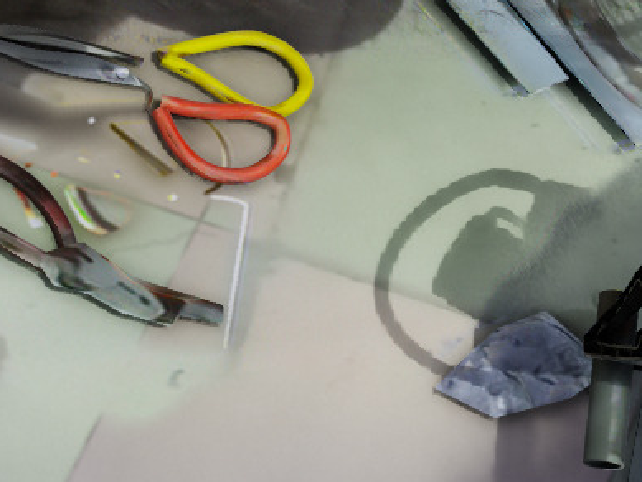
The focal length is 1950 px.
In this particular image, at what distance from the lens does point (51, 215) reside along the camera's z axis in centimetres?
122.8

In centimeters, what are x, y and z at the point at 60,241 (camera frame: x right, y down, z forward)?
(-16.4, 0.1, 122.2)

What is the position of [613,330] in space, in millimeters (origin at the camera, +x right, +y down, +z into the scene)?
(163, 50, 1110)

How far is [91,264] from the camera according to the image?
3.975ft

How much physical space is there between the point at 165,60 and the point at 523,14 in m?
0.245

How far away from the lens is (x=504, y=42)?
1.314m

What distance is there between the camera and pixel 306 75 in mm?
1286

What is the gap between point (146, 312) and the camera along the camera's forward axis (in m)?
1.207

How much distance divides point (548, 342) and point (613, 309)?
0.129 meters

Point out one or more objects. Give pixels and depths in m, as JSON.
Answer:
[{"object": "red handled pliers", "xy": [61, 266], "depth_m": 1.208}, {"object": "scissors", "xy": [193, 108], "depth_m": 1.265}]

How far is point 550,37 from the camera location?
131.7 cm

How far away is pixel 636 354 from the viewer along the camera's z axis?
1081mm

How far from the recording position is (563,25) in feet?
4.331
